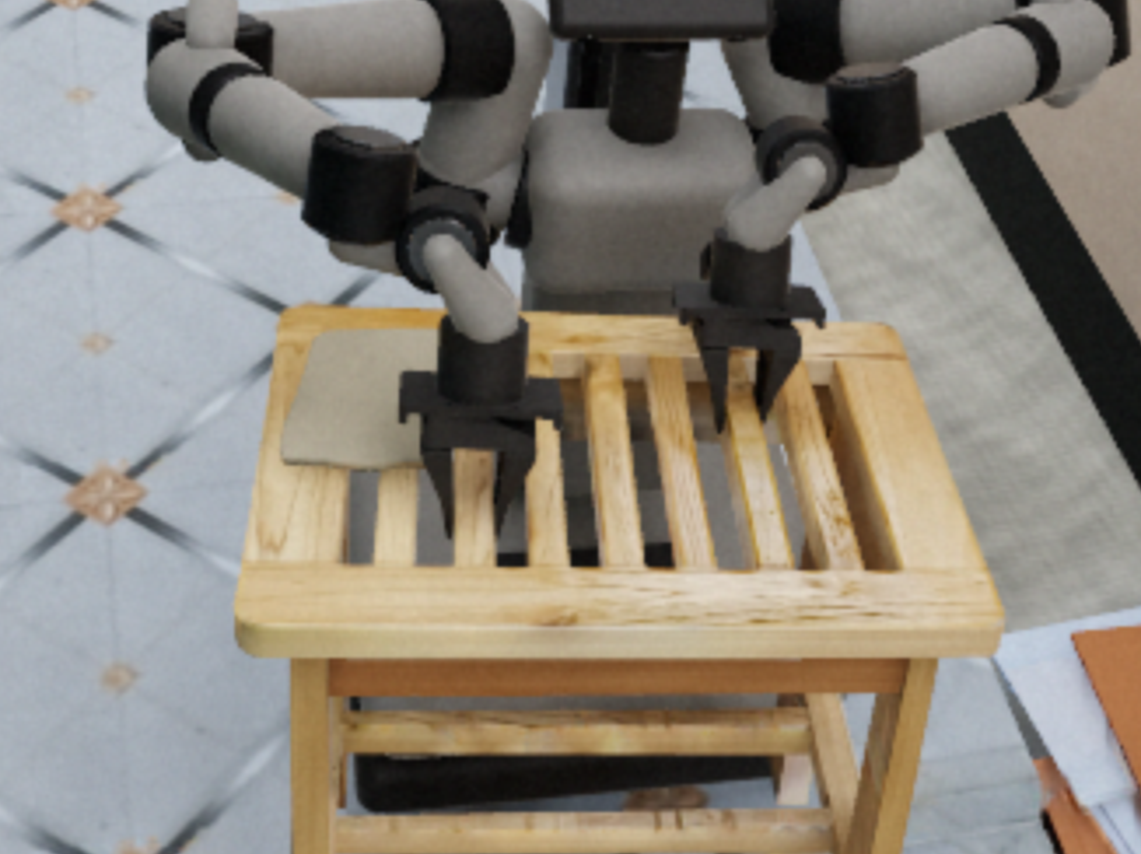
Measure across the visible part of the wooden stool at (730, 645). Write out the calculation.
Actual size ≈ 46.3 cm
Opposite edges: (238, 645), (1000, 645)
Size in pixels = 1000 - 238 = 762 px
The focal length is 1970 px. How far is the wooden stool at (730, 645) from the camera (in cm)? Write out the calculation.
Distance = focal length · actual size / size in pixels = 1970 · 46.3 / 762 = 119.7 cm
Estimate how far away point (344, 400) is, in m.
1.350
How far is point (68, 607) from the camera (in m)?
2.070
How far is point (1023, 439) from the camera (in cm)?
252.2
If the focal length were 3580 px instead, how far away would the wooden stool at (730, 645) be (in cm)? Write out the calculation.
Distance = focal length · actual size / size in pixels = 3580 · 46.3 / 762 = 217.5 cm
